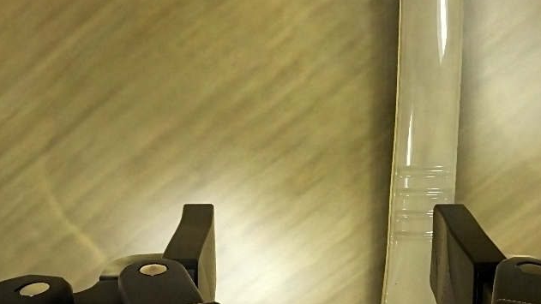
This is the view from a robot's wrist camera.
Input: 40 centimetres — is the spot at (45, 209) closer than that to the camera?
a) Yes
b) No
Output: a)
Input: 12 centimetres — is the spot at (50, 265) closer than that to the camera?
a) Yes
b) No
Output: b)
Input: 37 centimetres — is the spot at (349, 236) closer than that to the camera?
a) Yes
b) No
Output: a)
